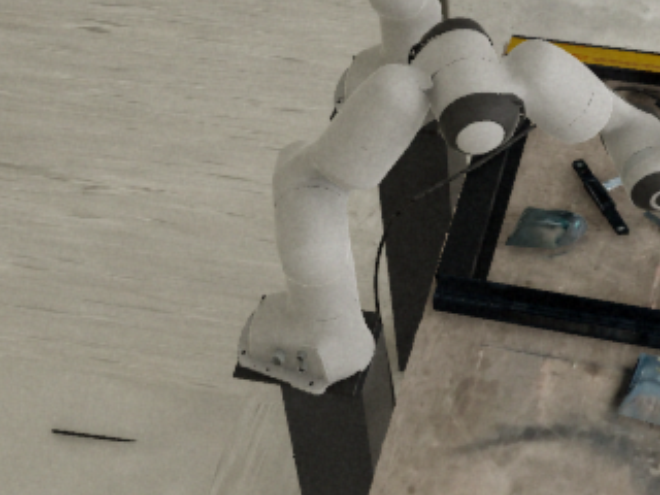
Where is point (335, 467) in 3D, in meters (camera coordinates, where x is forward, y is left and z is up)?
(3.133, -0.009, -0.375)

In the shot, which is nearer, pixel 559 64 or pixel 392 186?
pixel 559 64

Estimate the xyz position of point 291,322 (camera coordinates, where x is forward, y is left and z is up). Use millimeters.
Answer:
(2901, 60, -119)

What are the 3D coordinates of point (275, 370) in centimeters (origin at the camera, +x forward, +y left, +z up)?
(297.2, 8.8, -19.9)

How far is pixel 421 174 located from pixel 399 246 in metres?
0.224

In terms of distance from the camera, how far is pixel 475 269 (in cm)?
308.3

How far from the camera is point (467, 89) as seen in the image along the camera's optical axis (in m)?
2.518

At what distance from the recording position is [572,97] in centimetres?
257.7

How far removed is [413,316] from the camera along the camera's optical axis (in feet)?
12.312

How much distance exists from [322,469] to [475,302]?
1.345ft

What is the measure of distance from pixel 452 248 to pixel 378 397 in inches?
10.97

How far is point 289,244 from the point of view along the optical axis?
266.3 cm

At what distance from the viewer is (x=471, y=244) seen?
3.088 metres

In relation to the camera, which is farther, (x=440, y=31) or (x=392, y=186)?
(x=392, y=186)

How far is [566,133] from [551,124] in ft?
0.096

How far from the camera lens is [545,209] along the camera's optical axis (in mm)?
3124

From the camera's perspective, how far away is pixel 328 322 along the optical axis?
112.84 inches

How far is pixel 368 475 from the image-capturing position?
312.5 centimetres

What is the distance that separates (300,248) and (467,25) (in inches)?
15.72

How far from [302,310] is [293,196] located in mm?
229
